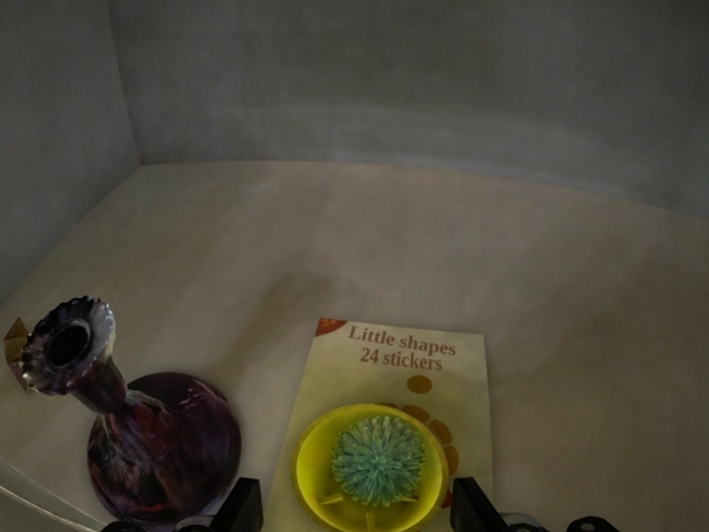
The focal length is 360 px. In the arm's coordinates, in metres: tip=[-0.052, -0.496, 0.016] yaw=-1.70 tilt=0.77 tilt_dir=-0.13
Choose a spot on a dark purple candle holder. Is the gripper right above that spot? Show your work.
Dark purple candle holder: at (150, 430)
Where the gripper would land: (357, 495)
Gap right in the image ≈ -0.092 m
Gap up in the image ≈ 0.018 m
Image right, in the arm's axes = (cos(yaw), sin(yaw)) = (cos(-1.70), sin(-1.70)) = (-0.129, -0.992)
Image up, in the arm's axes = (-sin(yaw), cos(yaw)) = (0.992, -0.129)
Move = gap right × image right + gap up × image up = -0.092 × (-0.129, -0.992) + 0.018 × (0.992, -0.129) = (0.030, 0.089) m
Goal = tip + move = (-0.052, -0.496) + (0.030, 0.089) = (-0.022, -0.407) m
Distance to move = √(0.030² + 0.089²) = 0.094 m
Lined up (within 0.02 m)? 0.094 ≥ 0.02, so no
